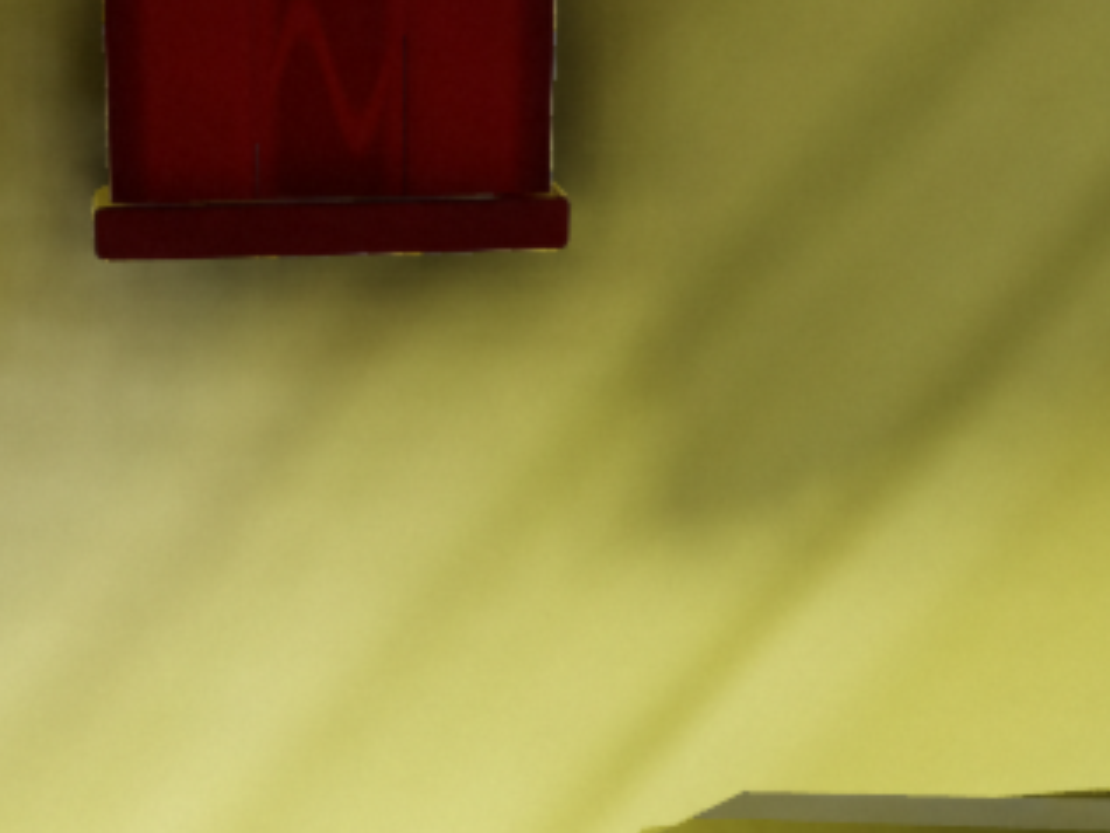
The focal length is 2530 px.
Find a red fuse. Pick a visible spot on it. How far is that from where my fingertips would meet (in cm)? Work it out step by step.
Where the fingertips would meet: at (47, 798), depth ≈ 8.6 cm
Red fuse: at (393, 138), depth ≈ 10.2 cm
Forward = object depth − fingertip depth = 10.2 − 8.6 = 1.6 cm
Right of the fingertips ≈ 1.3 cm
Down from the fingertips ≈ -2.5 cm
Straight-line distance = √(forward² + right² + down²) = √(1.6² + 1.3² + (-2.5)²) = 3.2 cm
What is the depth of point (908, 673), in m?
0.118
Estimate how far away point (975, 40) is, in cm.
10.5
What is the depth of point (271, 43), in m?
0.101
